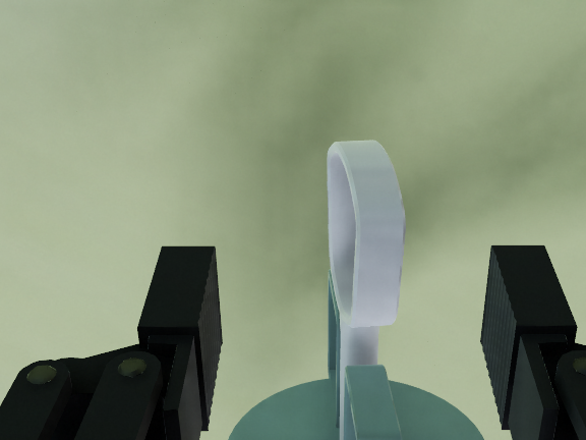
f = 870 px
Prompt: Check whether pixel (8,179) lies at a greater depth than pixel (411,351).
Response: Nope

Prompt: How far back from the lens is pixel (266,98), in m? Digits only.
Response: 0.297

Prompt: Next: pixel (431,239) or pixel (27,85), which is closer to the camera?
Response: pixel (27,85)

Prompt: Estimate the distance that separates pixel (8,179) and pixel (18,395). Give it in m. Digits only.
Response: 0.215

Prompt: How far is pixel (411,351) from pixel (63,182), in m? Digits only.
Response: 0.164

